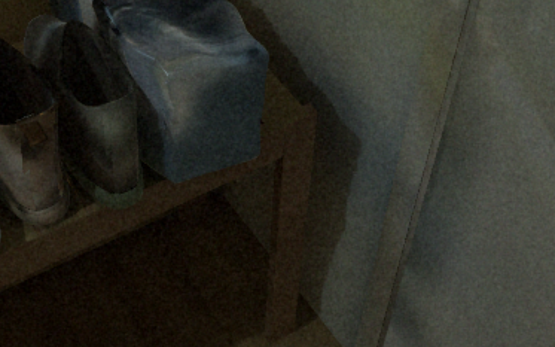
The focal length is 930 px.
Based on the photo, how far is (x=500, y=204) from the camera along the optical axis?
2.834 feet

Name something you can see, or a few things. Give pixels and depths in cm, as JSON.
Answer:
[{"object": "light blue box", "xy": [192, 128], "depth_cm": 86.5}]

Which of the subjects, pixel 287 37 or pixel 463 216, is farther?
pixel 287 37

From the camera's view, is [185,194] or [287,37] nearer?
[185,194]

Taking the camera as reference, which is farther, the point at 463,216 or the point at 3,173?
the point at 463,216

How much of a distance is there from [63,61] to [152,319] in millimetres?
590

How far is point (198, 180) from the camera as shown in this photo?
37.80 inches

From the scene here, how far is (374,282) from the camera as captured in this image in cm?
115.8

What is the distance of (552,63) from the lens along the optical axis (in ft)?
2.415

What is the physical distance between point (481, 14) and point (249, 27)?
0.450 metres

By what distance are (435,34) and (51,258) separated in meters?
0.423

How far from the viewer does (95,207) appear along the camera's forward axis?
0.898 metres

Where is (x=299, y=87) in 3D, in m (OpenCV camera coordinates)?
(0.026, -0.104, 1.129)

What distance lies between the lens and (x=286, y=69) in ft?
3.740

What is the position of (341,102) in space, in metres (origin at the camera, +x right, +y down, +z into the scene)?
(0.071, -0.080, 1.057)

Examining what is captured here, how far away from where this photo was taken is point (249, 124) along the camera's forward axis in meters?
0.901

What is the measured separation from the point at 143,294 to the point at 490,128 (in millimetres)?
697

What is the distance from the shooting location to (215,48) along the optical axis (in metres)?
0.832
